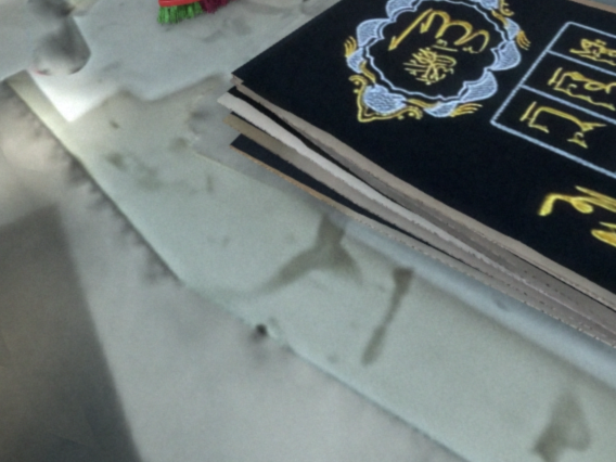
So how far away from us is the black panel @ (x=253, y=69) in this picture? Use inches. 11.7 inches
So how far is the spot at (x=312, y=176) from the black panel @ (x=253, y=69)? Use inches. 3.7 inches
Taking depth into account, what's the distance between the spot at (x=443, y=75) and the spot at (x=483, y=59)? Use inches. 1.5 inches
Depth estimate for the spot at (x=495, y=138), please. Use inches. 10.5 inches
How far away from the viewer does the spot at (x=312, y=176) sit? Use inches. 10.6 inches
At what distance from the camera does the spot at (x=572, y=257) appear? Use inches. 8.5 inches
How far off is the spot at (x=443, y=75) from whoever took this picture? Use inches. 11.8 inches
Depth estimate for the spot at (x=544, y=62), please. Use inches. 12.0 inches
